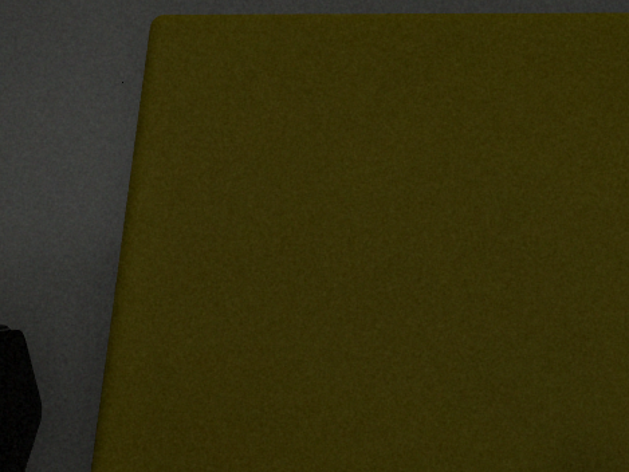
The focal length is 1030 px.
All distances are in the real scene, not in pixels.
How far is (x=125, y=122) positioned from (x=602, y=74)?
78 millimetres

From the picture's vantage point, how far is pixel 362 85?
88 mm

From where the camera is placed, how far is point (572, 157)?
0.084m

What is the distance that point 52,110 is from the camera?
0.482 feet

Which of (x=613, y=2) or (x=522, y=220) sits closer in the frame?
(x=522, y=220)

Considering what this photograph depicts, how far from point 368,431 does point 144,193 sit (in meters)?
0.027

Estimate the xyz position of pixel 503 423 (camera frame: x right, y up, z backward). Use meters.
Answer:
(0.014, -0.014, -0.075)

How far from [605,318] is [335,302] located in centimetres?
2.1

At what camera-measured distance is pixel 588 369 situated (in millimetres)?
77

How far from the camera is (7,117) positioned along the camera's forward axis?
0.147 metres

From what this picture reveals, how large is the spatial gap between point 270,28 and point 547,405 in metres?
0.041

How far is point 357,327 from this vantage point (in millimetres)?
79

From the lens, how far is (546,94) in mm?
87

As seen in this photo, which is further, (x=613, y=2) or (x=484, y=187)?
(x=613, y=2)

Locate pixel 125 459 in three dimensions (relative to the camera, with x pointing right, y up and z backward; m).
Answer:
(-0.014, -0.016, -0.076)

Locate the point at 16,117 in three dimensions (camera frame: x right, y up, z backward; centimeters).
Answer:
(-4.2, 1.7, -14.7)

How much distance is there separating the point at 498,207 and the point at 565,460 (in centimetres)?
2.1

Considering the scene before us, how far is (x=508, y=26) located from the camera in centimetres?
9.0

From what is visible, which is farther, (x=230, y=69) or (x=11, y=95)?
(x=11, y=95)

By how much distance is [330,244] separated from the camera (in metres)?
0.082
